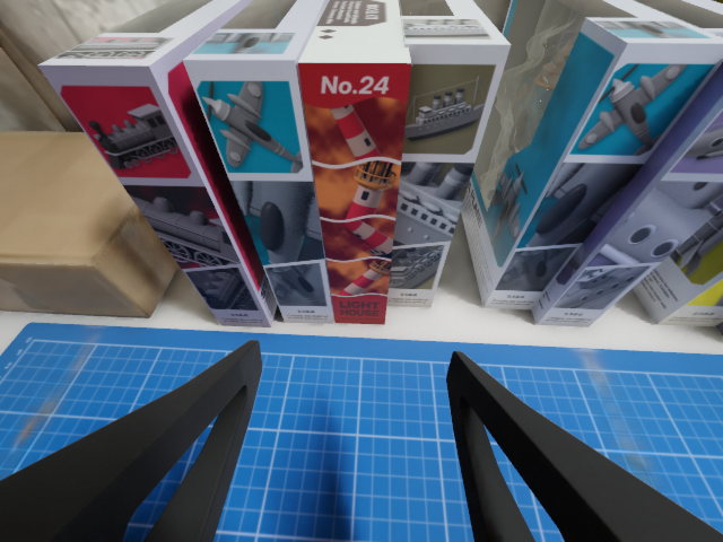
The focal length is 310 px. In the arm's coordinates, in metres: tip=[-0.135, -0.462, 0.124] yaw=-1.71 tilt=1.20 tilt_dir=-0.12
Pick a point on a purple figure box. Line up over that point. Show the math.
Purple figure box: pixel (693, 175)
Spot straight below the gripper: (359, 430)
Offset right in the image ~ 0.148 m
Offset up in the image ~ 0.081 m
Image right, in the arm's axes = (cos(yaw), sin(yaw)) = (cos(-1.71), sin(-1.71)) = (-0.139, -0.990)
Image up, in the arm's axes = (-sin(yaw), cos(yaw)) = (0.990, -0.139)
Move = offset right * image right + offset up * image up = 0.148 * (-0.139, -0.990) + 0.081 * (0.990, -0.139) = (0.060, -0.158) m
Target = tip + move = (-0.135, -0.462) + (0.060, -0.158) = (-0.075, -0.620) m
Distance to move = sqrt(0.060**2 + (-0.158)**2) = 0.169 m
Lined up to begin with (within 0.02 m)? 0.169 >= 0.02, so no
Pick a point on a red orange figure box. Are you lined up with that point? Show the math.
Red orange figure box: pixel (357, 45)
Spot straight below the gripper: (359, 430)
Offset right in the image ~ -0.003 m
Offset up in the image ~ 0.098 m
Image right, in the arm's axes = (cos(yaw), sin(yaw)) = (cos(-1.71), sin(-1.71)) = (-0.139, -0.990)
Image up, in the arm's axes = (-sin(yaw), cos(yaw)) = (0.990, -0.139)
Move = offset right * image right + offset up * image up = -0.003 * (-0.139, -0.990) + 0.098 * (0.990, -0.139) = (0.097, -0.011) m
Target = tip + move = (-0.135, -0.462) + (0.097, -0.011) = (-0.038, -0.473) m
Distance to move = sqrt(0.097**2 + (-0.011)**2) = 0.098 m
Lined up (within 0.02 m)? 0.098 >= 0.02, so no
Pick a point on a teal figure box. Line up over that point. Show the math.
Teal figure box: pixel (252, 105)
Spot straight below the gripper: (359, 430)
Offset right in the image ~ -0.042 m
Offset up in the image ~ 0.077 m
Image right, in the arm's axes = (cos(yaw), sin(yaw)) = (cos(-1.71), sin(-1.71)) = (-0.139, -0.990)
Image up, in the arm's axes = (-sin(yaw), cos(yaw)) = (0.990, -0.139)
Move = offset right * image right + offset up * image up = -0.042 * (-0.139, -0.990) + 0.077 * (0.990, -0.139) = (0.082, 0.031) m
Target = tip + move = (-0.135, -0.462) + (0.082, 0.031) = (-0.053, -0.431) m
Distance to move = sqrt(0.082**2 + 0.031**2) = 0.088 m
Lined up to begin with (within 0.02 m)? 0.088 >= 0.02, so no
